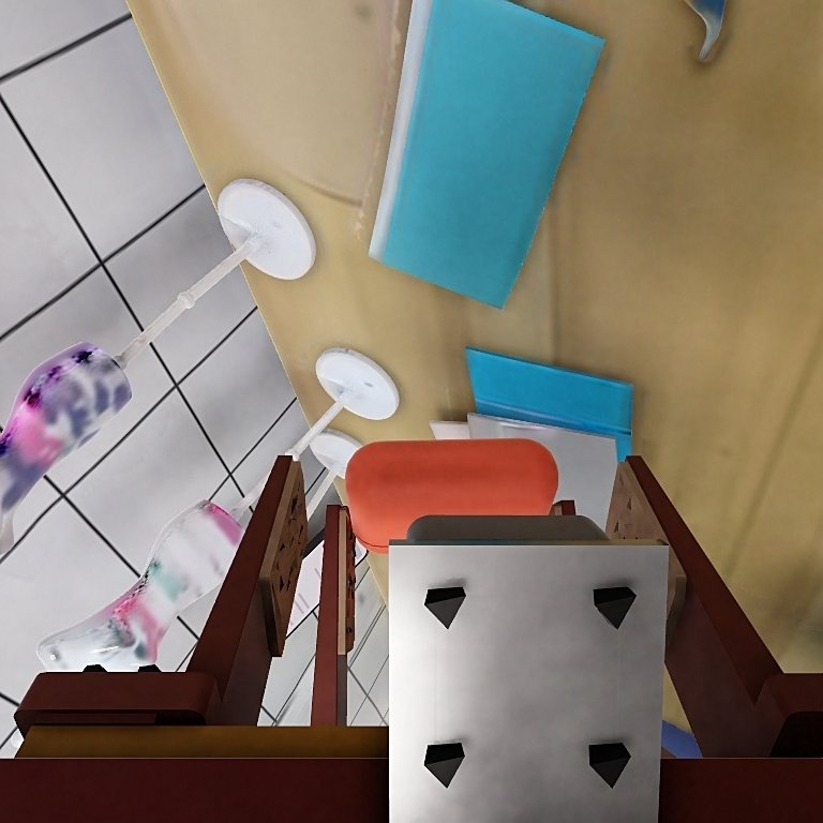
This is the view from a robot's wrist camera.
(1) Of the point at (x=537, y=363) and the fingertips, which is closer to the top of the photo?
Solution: The point at (x=537, y=363)
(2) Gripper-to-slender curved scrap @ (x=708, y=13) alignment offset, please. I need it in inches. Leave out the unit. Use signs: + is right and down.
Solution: +3.1, -4.1
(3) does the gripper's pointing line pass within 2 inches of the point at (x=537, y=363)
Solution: No
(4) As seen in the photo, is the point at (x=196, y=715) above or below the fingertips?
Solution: Below
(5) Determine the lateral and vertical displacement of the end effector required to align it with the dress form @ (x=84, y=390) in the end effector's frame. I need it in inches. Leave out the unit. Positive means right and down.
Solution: -5.8, +1.2
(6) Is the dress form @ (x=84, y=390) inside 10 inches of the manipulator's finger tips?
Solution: Yes
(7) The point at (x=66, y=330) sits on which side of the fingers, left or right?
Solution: left
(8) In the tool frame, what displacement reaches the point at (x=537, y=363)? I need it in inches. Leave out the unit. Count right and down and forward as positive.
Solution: +2.2, +2.2, +7.5
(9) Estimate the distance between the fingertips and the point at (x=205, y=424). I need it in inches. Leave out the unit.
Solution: 14.1
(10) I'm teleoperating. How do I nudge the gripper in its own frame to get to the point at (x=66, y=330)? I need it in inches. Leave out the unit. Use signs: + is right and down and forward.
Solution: -8.1, +1.8, +8.3
